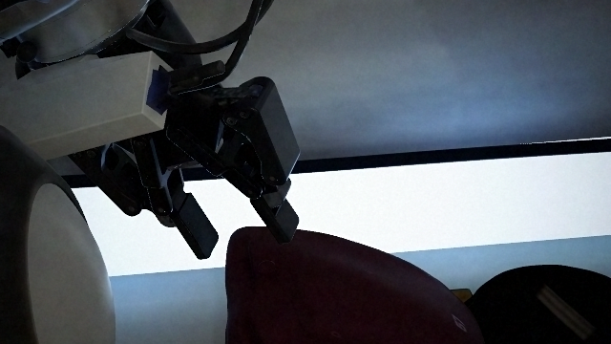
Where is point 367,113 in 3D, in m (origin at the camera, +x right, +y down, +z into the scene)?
(0.045, -0.043, 1.303)

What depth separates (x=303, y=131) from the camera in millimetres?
1306

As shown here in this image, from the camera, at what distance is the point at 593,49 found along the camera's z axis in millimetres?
1297

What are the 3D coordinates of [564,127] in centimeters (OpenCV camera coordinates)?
(19.4, -3.3, 134.0)

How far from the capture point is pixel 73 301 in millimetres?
476

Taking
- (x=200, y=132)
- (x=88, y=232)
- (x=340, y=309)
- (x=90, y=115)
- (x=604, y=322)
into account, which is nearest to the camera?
(x=88, y=232)

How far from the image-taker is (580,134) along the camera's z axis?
134.6 cm

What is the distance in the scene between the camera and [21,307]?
0.457 metres

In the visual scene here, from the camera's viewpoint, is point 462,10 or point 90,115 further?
point 462,10

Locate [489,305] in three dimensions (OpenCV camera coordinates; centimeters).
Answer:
(12.7, 9.2, 123.8)

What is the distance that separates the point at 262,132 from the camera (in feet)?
3.252

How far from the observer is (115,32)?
0.948 m

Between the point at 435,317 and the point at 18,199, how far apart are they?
680 mm

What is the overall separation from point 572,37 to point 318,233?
250mm

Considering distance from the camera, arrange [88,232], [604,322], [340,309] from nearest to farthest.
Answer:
[88,232] → [340,309] → [604,322]

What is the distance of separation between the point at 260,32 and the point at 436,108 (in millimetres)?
155

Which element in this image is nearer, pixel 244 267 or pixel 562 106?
pixel 244 267

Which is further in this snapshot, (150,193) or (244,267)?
(244,267)

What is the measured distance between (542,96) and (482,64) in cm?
5.9

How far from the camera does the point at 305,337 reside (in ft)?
3.565

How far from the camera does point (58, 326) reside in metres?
0.469

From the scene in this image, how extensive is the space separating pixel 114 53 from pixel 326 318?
9.01 inches

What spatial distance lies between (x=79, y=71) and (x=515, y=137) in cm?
49.9
